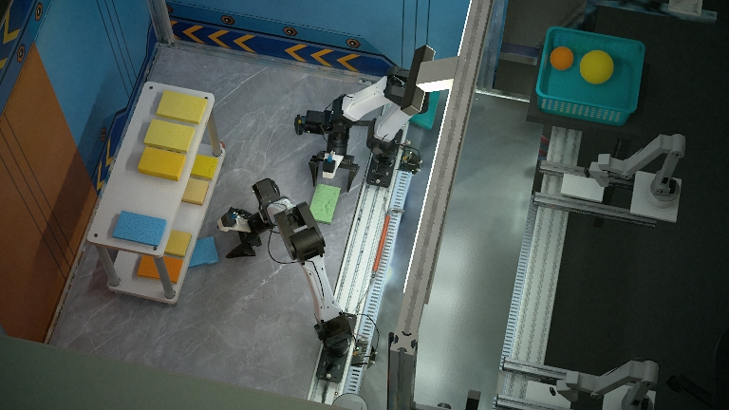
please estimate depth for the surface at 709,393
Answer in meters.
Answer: 4.0 m
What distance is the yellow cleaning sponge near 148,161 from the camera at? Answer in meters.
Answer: 3.2 m
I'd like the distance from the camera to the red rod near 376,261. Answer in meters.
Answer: 3.5 m
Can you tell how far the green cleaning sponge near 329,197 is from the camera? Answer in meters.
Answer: 3.6 m
